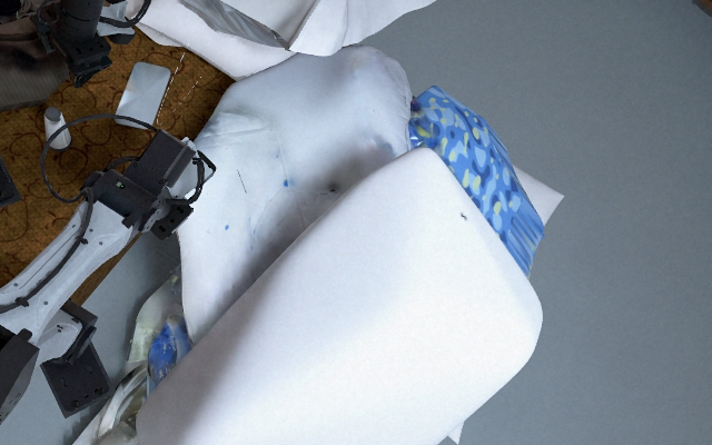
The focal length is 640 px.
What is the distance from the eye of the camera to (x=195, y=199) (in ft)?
2.92

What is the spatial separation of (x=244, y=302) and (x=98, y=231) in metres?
0.34

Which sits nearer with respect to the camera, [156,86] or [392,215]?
[392,215]

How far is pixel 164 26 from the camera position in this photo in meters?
1.29

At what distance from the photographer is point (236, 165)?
1.14 meters

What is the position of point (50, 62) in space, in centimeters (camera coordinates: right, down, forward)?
(-56.4, -29.5, 119.1)

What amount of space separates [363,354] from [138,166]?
1.253ft

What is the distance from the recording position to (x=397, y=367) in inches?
35.00

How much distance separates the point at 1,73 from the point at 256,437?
78.8 centimetres

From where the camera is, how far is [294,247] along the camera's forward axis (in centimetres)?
98.2

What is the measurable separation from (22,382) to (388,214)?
1.685 feet

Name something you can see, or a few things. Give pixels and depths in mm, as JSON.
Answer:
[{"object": "smartphone", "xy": [147, 90], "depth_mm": 1333}, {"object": "large white cushion", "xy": [344, 356], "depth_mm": 874}]

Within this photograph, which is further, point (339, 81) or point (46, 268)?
point (339, 81)

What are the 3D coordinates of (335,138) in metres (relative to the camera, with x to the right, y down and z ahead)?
(-0.038, -0.156, 1.197)

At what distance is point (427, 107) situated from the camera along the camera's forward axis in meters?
1.28

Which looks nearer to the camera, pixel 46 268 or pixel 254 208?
pixel 46 268

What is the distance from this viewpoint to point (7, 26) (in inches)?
46.55

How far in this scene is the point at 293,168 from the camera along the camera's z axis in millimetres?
1183
